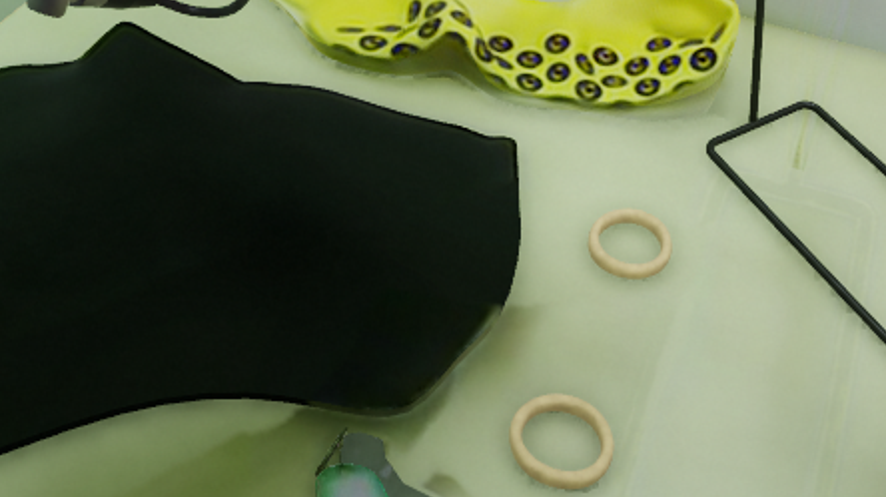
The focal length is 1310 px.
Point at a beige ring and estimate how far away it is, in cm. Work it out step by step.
Pixel: (521, 452)
Opposite edges: (524, 405), (598, 478)
Apparent size = √((598 − 524)² + (478 − 405)²) = 104 px
Real size ≈ 4.1 cm
Distance = focal length × real size ÷ apparent size = 1310 × 4.1 ÷ 104 = 51.6 cm
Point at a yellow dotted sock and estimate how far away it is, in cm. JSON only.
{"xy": [537, 56], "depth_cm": 66.7}
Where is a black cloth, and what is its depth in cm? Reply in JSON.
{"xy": [20, 296], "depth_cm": 50.0}
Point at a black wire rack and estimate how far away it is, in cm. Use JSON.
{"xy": [715, 142], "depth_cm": 63.7}
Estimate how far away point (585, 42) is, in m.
0.68
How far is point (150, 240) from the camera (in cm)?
52.3
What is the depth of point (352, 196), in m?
0.55
